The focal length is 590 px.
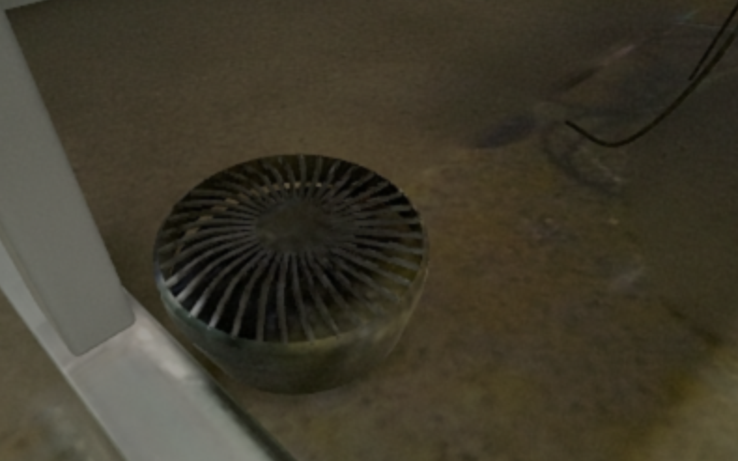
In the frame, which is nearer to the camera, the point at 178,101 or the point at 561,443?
the point at 561,443

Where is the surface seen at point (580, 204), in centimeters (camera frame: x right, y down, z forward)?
(21.1, -2.7, 59.0)

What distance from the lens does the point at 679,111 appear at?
72.6cm

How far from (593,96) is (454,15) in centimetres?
36.7

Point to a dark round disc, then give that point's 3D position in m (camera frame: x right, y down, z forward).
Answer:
(309, 249), at (-0.043, 0.013, 0.422)

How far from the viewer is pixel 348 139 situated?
0.717 metres

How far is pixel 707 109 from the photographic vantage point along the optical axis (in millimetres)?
726

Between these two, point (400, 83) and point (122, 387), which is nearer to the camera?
point (122, 387)

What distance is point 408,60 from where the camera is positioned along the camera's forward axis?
89.4 centimetres

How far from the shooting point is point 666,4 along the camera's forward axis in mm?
1022

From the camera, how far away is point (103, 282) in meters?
0.408

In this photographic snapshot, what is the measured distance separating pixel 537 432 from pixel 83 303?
1.056ft

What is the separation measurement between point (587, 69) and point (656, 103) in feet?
0.406

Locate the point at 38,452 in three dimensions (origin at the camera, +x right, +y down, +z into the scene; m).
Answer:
(-0.228, 0.153, 0.404)

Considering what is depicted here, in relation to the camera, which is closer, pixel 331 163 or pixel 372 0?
pixel 331 163

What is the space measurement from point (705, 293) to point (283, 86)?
599 millimetres

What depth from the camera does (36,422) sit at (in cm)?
42.3

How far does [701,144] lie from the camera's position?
664 millimetres
